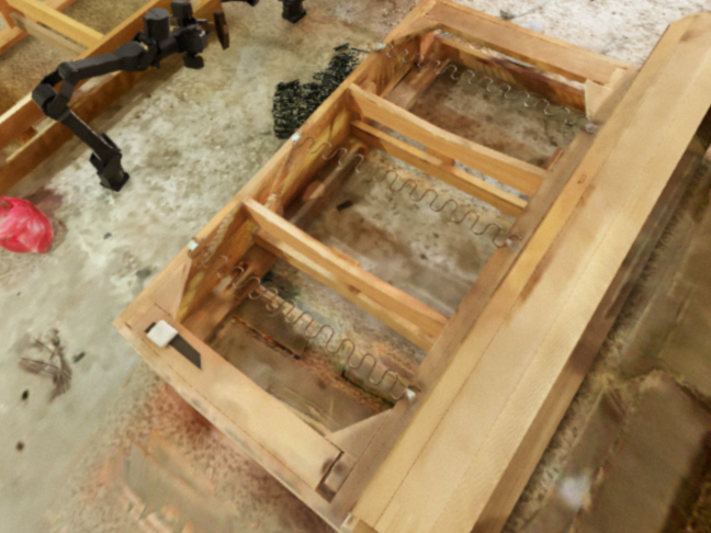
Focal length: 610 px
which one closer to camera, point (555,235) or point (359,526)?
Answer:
Checking point (555,235) against point (359,526), the one with less depth is point (359,526).
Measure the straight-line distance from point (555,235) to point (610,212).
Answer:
The 3D distance between point (555,235) and point (610,212) comes to 10.5 cm.
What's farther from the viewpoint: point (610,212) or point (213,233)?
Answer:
Of point (610,212) and point (213,233), the camera is farther from point (213,233).
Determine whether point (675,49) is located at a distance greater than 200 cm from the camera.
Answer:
no
